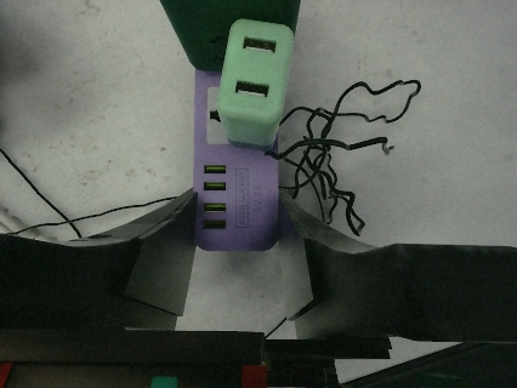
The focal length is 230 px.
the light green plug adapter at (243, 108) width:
2.6 cm.
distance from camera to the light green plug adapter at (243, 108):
8.8 cm.
